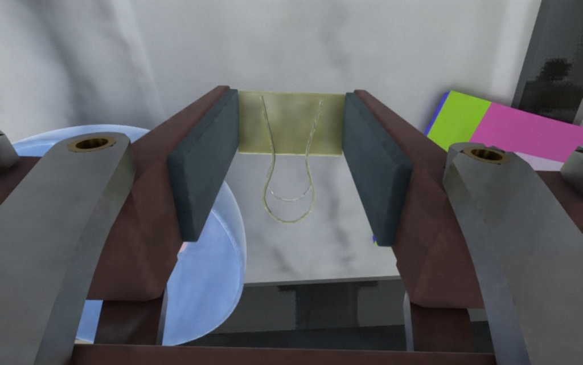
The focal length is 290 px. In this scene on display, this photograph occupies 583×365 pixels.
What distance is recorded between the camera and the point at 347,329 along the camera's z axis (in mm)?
362

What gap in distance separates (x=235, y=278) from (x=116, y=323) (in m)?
0.147

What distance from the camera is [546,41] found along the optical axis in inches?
6.90

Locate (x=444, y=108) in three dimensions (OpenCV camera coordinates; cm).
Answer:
(9.7, -4.7, 18.7)

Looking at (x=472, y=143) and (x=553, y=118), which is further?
(x=553, y=118)

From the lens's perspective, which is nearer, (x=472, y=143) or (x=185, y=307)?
(x=472, y=143)

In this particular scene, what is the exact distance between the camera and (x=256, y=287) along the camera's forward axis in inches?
10.93

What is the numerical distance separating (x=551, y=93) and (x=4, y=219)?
0.261 metres

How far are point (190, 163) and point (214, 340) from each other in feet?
1.220

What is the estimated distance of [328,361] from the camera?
0.021m

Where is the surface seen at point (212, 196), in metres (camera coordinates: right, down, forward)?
(-0.020, 0.003, 0.073)

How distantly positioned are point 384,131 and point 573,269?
49 mm

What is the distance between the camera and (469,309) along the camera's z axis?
29.3cm

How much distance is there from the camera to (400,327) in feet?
1.184

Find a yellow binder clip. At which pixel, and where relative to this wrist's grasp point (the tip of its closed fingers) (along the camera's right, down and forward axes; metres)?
(296, 133), offset (0.002, 0.006, 0.000)

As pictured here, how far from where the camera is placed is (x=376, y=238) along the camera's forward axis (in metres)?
0.063

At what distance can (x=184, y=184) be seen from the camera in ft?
0.178

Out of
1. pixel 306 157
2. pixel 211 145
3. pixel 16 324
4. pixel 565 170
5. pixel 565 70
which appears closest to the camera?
pixel 16 324
